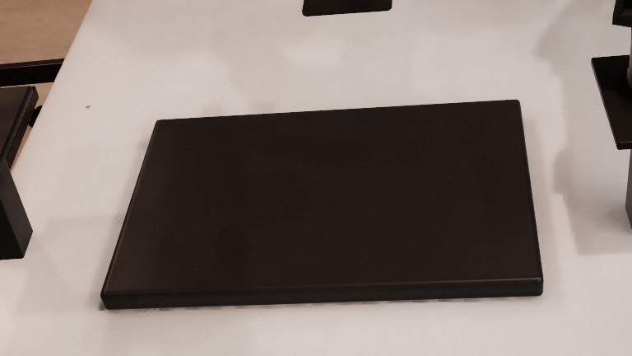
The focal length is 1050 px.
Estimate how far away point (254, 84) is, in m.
1.174
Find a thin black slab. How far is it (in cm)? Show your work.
Location: (462, 175)
Edges: (126, 212), (532, 197)
Size in pixels = √((532 - 126)² + (212 - 197)²) = 406 px
Physical size ≈ 37.7 cm
Depth = focal length × physical size / size in pixels = 1050 × 37.7 / 406 = 97.5 cm
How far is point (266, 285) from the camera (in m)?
0.891
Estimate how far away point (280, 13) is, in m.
1.289
